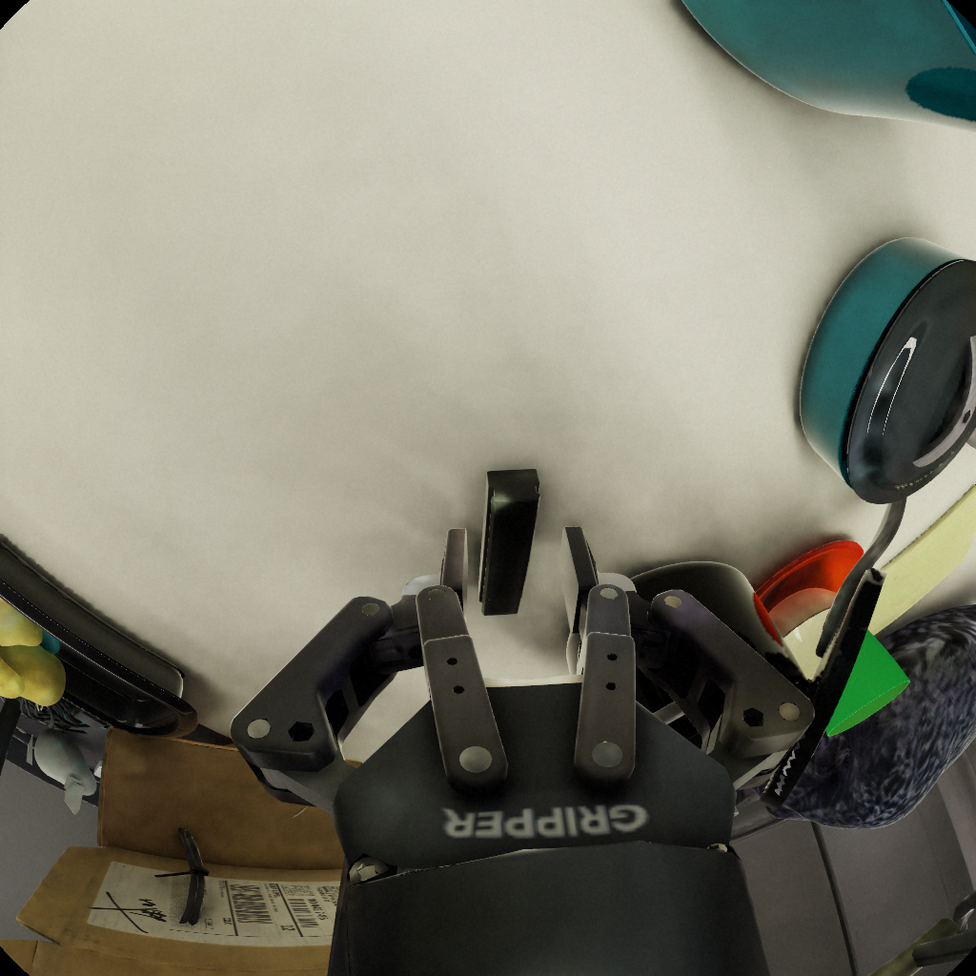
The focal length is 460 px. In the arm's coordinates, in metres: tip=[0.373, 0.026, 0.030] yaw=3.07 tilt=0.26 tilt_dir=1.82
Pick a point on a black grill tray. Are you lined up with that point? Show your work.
Black grill tray: at (147, 699)
Spot straight below the gripper: (510, 527)
Offset right in the picture ≈ -0.292 m
Offset up in the picture ≈ -0.183 m
Picture right, in the arm's axes = (cos(yaw), sin(yaw)) = (cos(3.07), sin(3.07)) = (-0.997, 0.072)
Picture up, in the arm's axes = (-sin(yaw), cos(yaw)) = (-0.072, -0.997)
Move = offset right × picture right + offset up × picture up = -0.292 × (-0.997, 0.072) + (-0.183) × (-0.072, -0.997) = (0.304, 0.161) m
New position = tip + move = (0.373, 0.026) + (0.304, 0.161) = (0.677, 0.187) m
Distance to move = √(0.304² + 0.161²) = 0.344 m
Lined up (within 0.02 m)? 0.344 ≥ 0.02, so no
